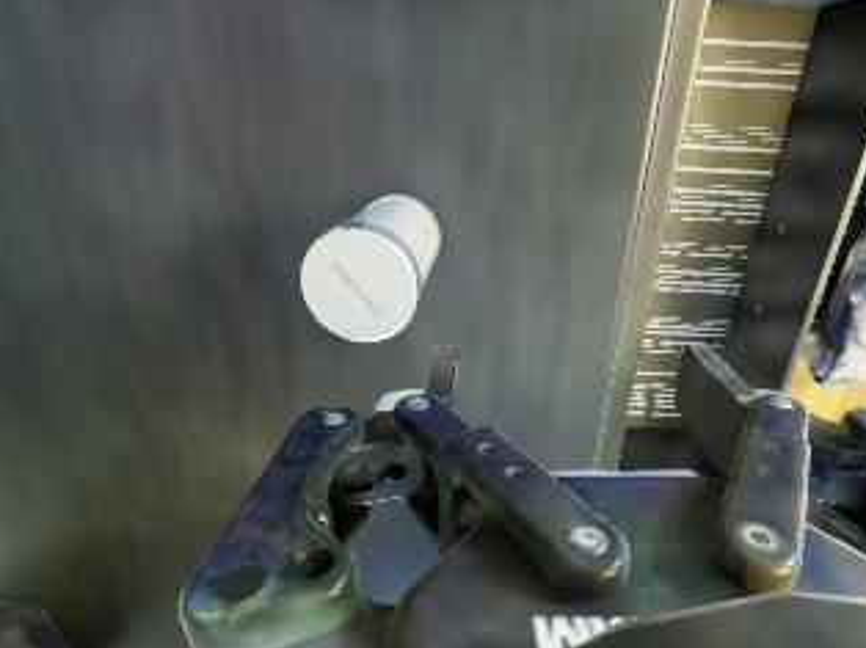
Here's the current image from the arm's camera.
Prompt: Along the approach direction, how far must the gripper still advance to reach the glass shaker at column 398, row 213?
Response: 7.8 cm.

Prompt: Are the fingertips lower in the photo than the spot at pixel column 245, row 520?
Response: No.

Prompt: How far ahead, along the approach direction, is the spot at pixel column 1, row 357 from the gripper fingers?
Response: 14.2 cm.

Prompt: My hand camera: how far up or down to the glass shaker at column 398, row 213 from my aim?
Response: 3.7 cm up.

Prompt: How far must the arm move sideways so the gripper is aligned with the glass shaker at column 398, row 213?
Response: 6.3 cm to the left.

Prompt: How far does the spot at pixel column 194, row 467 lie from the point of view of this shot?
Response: 36.0 cm.

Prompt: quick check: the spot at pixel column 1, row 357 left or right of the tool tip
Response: Left.

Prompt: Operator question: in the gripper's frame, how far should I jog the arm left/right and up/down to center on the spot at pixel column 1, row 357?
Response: 32.1 cm to the left; 5.6 cm down.

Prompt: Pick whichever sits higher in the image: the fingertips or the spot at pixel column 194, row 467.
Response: The fingertips.

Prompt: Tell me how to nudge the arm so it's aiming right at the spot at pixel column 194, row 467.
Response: 22.1 cm to the left; 13.7 cm down.

